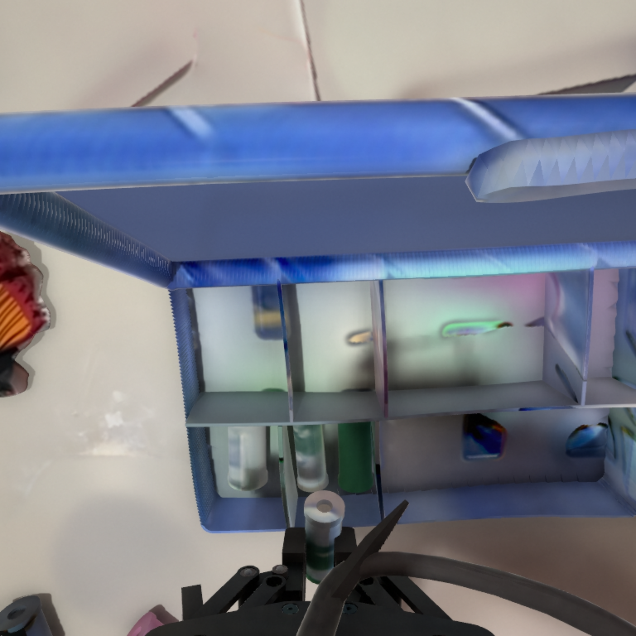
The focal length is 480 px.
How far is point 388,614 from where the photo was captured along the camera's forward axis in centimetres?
12.9

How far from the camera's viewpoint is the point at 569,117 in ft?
0.224

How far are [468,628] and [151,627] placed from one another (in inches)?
7.59

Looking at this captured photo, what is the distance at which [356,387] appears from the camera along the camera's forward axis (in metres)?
0.228

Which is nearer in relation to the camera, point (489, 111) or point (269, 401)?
point (489, 111)

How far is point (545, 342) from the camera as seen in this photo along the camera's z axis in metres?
0.220

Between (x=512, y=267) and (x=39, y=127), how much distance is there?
15.8 centimetres

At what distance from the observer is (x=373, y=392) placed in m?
0.227

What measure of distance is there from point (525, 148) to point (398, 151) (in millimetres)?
17

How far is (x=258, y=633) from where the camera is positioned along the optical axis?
122mm

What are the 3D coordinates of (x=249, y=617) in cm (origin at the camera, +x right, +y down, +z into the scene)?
(-1.8, 8.0, 12.8)

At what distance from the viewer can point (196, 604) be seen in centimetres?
14.3

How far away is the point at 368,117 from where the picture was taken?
0.225ft

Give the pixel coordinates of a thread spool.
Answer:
(251, 448)

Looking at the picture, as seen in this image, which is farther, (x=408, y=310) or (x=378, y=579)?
(x=408, y=310)

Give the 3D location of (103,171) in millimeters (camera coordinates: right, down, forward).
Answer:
(-30, -21, 68)

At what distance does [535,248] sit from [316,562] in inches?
5.65

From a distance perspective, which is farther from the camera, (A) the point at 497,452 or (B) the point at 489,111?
(A) the point at 497,452
